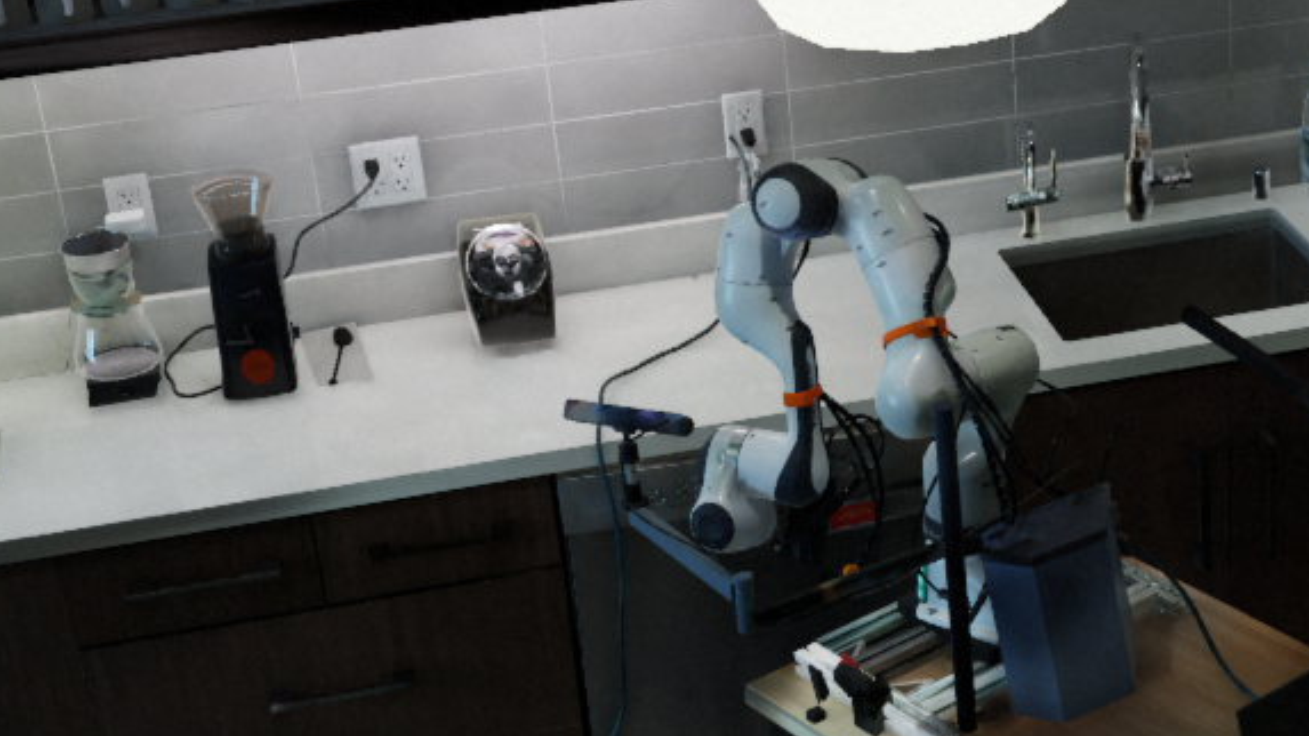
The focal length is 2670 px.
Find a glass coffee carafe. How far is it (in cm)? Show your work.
Position in the image: (140, 346)
Opposite edges: (61, 349), (157, 336)
Size in the image = sqrt((157 - 61)**2 + (349 - 336)**2) = 97 px
Real size ~ 15.8 cm
Distance from the camera = focal length * real size / size in the image = 2670 * 15.8 / 97 = 434.9 cm
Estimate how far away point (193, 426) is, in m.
4.24
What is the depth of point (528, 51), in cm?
444.3
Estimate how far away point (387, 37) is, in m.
4.37
